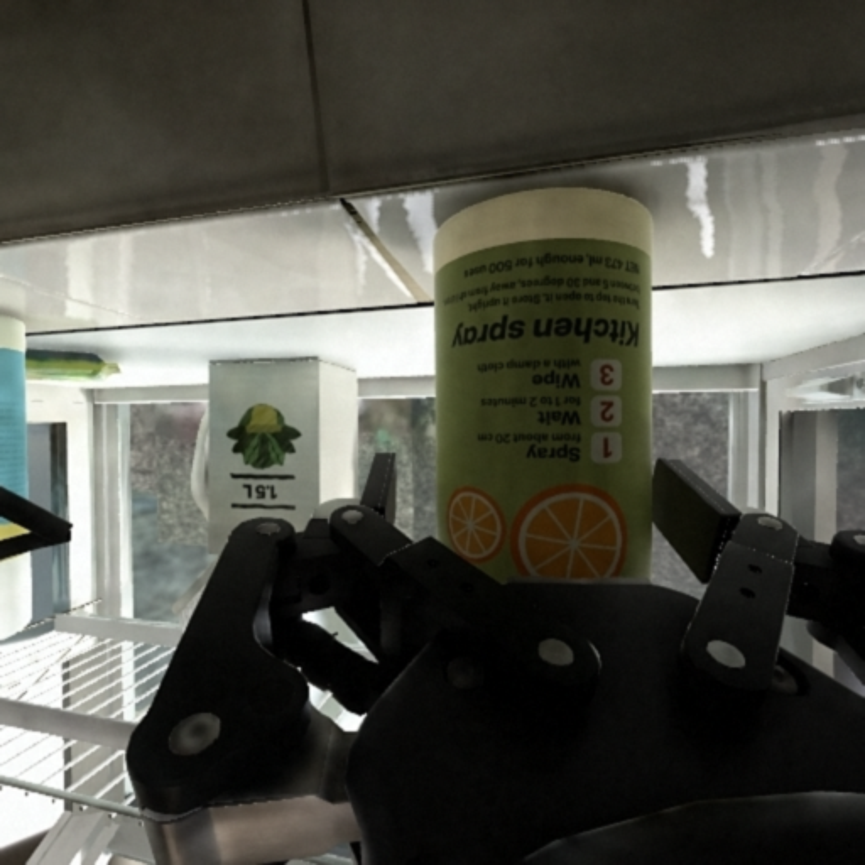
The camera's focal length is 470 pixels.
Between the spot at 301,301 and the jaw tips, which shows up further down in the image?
The jaw tips are further down in the image.
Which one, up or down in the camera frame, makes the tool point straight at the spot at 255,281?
Up, in the image.
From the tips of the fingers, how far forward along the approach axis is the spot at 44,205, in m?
Looks like 0.023 meters.
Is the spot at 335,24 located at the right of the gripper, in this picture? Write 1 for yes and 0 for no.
0
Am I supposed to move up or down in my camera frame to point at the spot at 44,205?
Direction: up.
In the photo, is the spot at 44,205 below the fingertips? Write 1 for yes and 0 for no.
0.
